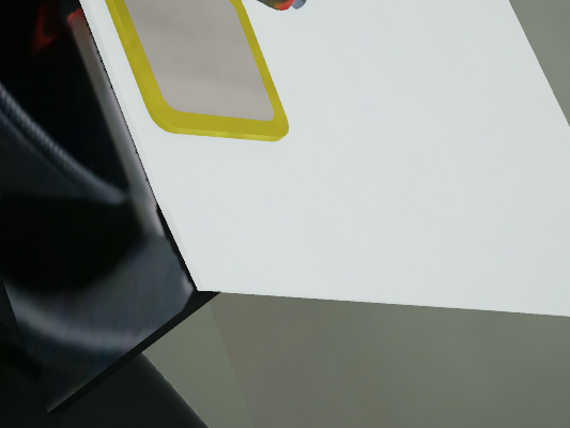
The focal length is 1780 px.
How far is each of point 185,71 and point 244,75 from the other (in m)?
0.092

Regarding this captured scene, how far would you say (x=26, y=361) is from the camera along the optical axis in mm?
1737

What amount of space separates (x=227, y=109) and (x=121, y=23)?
0.136 metres

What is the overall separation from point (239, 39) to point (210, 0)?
4.9 cm

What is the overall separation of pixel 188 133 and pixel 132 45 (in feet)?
0.322

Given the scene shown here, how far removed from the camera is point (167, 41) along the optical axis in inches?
67.79

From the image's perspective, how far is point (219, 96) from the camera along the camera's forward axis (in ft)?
5.697

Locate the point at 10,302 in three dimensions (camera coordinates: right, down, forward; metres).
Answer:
(-0.273, 0.088, 1.765)

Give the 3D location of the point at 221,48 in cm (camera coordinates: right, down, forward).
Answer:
(-6.3, -16.5, 178.7)

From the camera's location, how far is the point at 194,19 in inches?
70.01

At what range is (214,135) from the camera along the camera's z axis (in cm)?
170.7

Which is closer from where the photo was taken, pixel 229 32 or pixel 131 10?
pixel 131 10

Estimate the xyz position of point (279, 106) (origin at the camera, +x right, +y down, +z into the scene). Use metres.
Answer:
(-0.005, -0.109, 1.809)

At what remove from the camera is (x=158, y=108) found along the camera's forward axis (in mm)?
1651

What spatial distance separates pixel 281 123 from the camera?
5.886ft

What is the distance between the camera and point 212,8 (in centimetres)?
181.6

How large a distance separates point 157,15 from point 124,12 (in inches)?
1.89

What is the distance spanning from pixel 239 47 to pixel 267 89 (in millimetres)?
52

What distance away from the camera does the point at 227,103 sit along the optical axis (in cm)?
174.0
